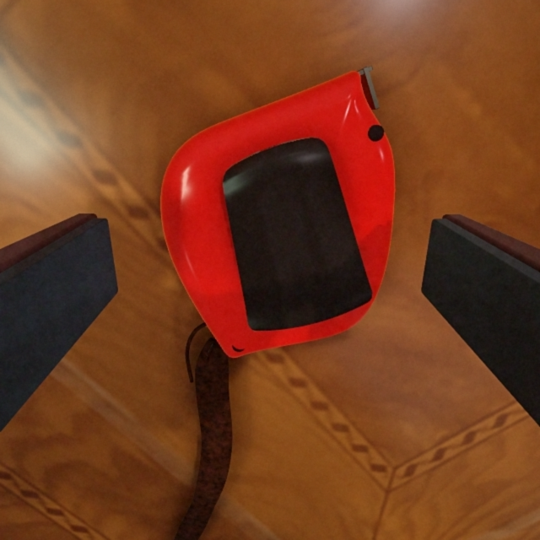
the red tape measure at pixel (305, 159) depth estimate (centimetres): 10.2
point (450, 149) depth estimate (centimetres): 14.2
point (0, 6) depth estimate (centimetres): 12.4
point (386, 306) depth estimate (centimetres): 16.5
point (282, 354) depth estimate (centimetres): 17.3
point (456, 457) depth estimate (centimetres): 19.6
